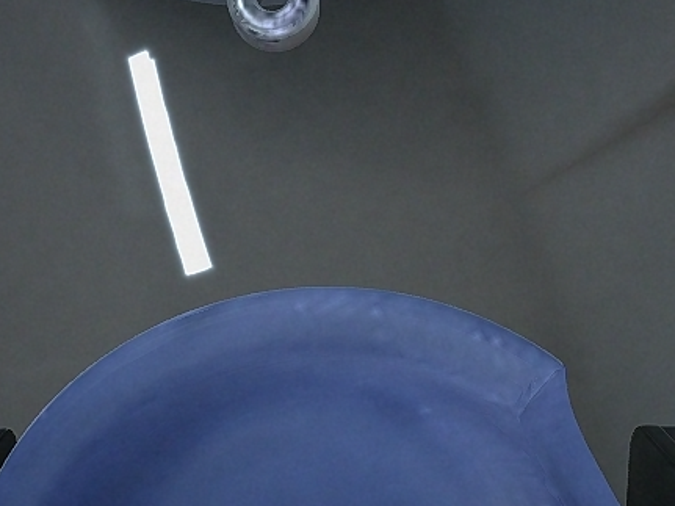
Query: Tell me the distance from the viewpoint to the spot at pixel (x=243, y=502). Roughly is fine.
Result: 4 inches
Query: What distance is the spot at pixel (x=415, y=494) from the camera at? Roughly is fine.
Result: 4 inches
Query: Give the depth of the spot at pixel (x=564, y=393) relative to the camera. Roughly is fine.
Result: 3 inches
Query: Straight-line distance, the spot at pixel (x=147, y=342) to the spot at pixel (x=243, y=502)? Roughly is fine.
Result: 1 inch
